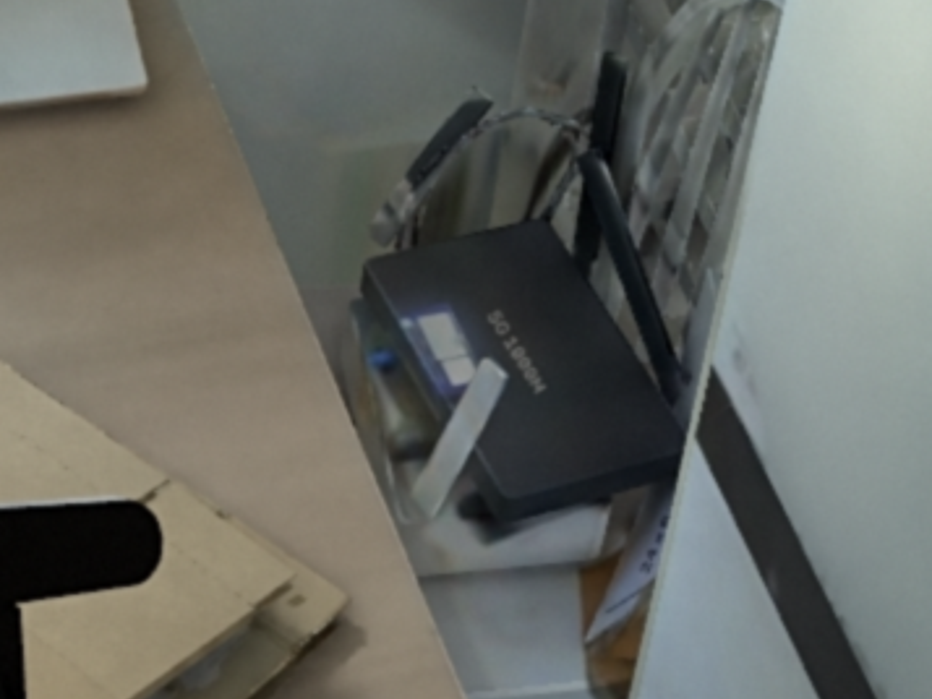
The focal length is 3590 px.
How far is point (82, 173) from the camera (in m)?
2.59
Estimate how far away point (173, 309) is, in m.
2.50
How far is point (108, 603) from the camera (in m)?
2.20
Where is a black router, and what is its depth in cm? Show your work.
Pixel: (434, 301)
Edges: (479, 89), (552, 511)
Apparent size = √((552 − 479)² + (511 − 89)²) = 428 px
Physical size ≈ 33.3 cm
Depth = focal length × physical size / apparent size = 3590 × 33.3 / 428 = 279.3 cm
